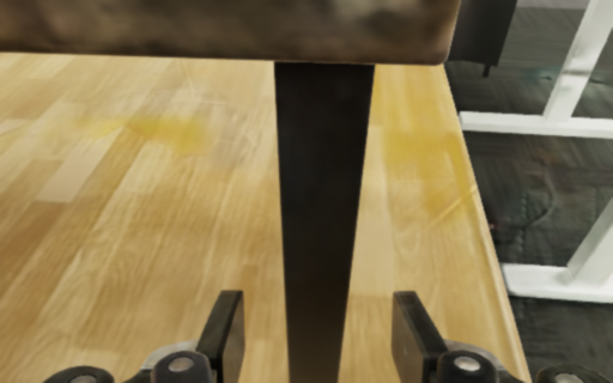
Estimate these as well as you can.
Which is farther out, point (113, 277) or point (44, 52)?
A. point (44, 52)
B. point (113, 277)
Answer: B
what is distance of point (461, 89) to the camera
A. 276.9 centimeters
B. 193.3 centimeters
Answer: B
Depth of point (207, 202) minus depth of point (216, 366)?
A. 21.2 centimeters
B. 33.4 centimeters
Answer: A
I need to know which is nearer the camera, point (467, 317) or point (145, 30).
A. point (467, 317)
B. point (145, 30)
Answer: B
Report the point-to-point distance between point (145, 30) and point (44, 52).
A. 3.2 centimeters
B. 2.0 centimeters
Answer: B
